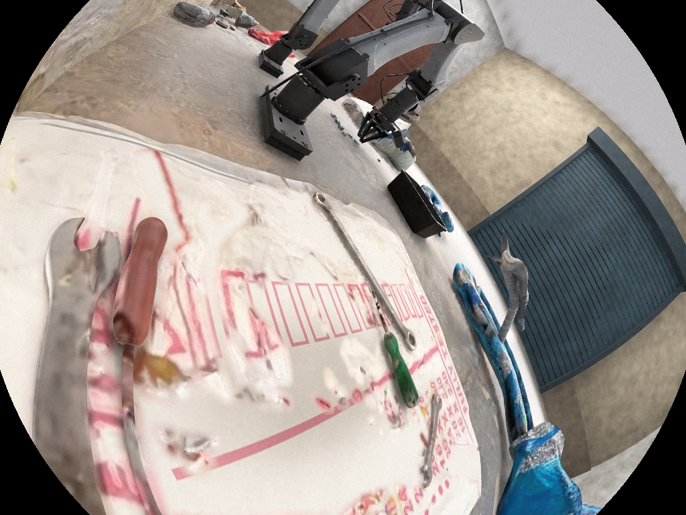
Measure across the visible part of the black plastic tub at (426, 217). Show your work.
Actual size ≈ 17.1 cm
Edges: (397, 176), (432, 235)
Apparent size = √((432 − 397)² + (235 − 176)²) = 69 px
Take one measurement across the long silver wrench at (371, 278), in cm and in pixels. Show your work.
Actual size ≈ 23.5 cm
Edges: (316, 191), (415, 349)
Apparent size = √((415 − 316)² + (349 − 191)²) = 186 px
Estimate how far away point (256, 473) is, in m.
0.09
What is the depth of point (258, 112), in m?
0.34
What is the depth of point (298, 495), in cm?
9.8
